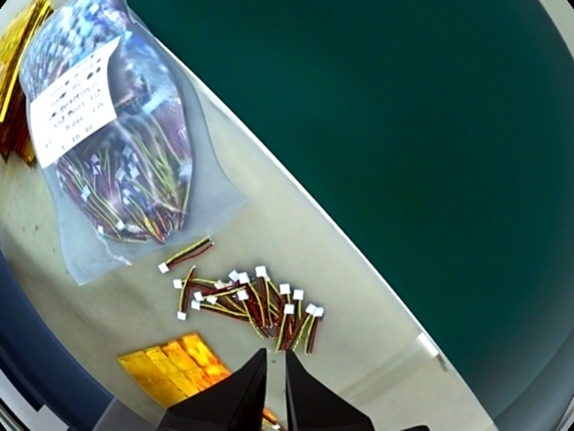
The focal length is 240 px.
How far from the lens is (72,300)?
0.174 metres

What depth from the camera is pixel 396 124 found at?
0.528 feet

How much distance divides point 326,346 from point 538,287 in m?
0.310

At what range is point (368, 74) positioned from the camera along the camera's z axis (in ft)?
0.507

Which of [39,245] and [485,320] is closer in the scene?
[39,245]

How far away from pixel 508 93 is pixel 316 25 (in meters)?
0.207

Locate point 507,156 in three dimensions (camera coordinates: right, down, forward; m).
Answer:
(0.216, -0.058, 0.165)

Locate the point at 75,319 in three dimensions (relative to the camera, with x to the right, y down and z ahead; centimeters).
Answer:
(-23.3, 11.4, 17.8)

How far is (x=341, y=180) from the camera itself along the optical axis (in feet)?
0.550

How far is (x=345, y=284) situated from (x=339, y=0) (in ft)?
0.756

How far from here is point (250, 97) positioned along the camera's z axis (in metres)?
0.157

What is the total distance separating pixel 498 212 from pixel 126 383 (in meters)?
0.440

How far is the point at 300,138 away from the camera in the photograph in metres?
0.162

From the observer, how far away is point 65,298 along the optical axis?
17.4cm

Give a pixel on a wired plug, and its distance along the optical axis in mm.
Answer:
[289,307], 165 mm

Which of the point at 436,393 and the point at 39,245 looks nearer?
the point at 39,245

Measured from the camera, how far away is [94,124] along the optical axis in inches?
3.83

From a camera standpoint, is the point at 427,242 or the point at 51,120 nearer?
the point at 51,120
